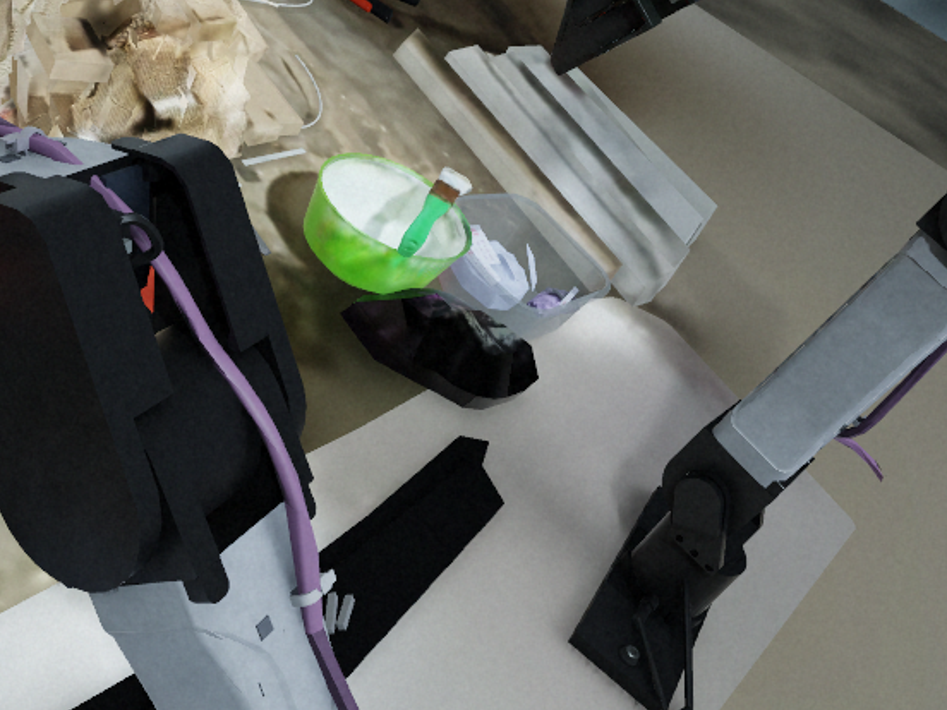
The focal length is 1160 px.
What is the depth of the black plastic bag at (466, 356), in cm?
96.4
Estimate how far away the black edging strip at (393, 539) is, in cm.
76.9
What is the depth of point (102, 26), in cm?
93.9
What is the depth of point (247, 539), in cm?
37.5
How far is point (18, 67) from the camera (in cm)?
91.4
